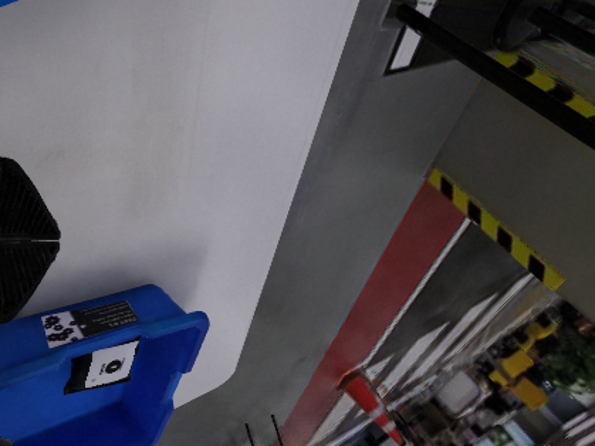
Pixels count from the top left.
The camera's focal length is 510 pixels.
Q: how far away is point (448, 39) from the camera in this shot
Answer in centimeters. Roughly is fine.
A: Roughly 157 centimeters.
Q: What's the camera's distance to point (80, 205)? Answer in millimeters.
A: That's 406 millimeters.
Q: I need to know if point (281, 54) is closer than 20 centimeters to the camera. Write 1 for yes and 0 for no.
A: 0
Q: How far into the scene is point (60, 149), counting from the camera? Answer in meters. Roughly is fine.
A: Roughly 0.36 meters from the viewpoint.
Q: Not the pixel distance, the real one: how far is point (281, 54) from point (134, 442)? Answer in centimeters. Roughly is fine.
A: Estimated: 55 centimeters.
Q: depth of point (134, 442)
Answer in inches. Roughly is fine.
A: Estimated at 27 inches.
